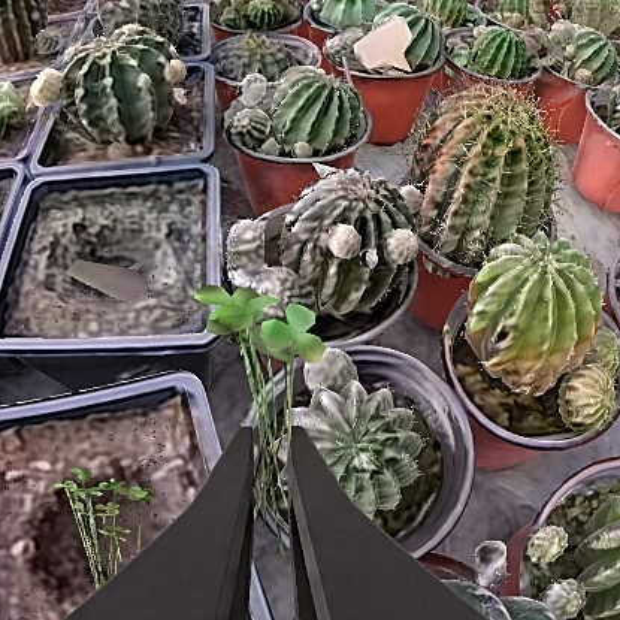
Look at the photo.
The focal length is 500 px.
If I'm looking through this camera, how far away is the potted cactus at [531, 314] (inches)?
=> Approximately 8.9in.
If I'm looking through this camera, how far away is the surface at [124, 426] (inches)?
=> Approximately 9.3in.
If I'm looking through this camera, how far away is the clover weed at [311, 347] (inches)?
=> Approximately 3.6in.
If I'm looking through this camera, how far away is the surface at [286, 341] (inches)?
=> Approximately 3.5in.
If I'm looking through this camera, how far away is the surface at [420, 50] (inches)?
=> Approximately 16.4in.
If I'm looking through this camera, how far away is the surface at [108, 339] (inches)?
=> Approximately 9.6in.
